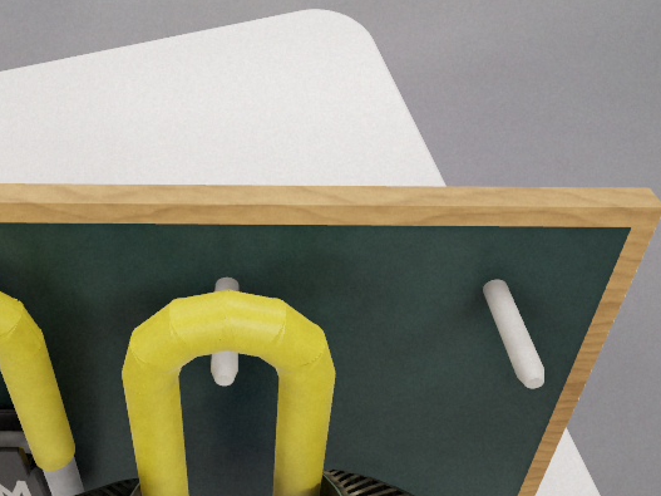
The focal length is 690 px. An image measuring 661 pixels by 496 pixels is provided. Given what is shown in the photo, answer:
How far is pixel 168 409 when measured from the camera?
15.0 cm

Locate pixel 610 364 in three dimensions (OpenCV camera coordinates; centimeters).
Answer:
(45.8, 19.0, 124.5)

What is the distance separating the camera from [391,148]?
1.388 ft

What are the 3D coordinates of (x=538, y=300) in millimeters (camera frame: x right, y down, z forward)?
(53, 13, 188)

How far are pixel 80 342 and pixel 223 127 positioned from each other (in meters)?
0.25

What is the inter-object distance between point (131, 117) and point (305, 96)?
4.35 inches

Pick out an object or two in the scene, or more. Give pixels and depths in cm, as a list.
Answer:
- yellow u-shaped tube (299, 402): 15.0 cm

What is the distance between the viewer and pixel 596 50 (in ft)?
5.17

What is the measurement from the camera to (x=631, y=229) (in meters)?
0.17

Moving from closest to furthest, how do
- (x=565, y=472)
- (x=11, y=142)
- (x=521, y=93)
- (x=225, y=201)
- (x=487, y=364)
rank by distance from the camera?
1. (x=225, y=201)
2. (x=487, y=364)
3. (x=565, y=472)
4. (x=11, y=142)
5. (x=521, y=93)

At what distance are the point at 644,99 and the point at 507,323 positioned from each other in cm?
151.8

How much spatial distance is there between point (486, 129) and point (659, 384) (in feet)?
1.81

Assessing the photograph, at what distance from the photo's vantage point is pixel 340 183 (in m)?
0.41

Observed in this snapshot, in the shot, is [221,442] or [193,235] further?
[221,442]

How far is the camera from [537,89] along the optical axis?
59.34 inches

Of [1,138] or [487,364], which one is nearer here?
[487,364]

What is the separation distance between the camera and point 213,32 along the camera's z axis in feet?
1.48

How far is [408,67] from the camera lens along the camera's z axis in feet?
4.92
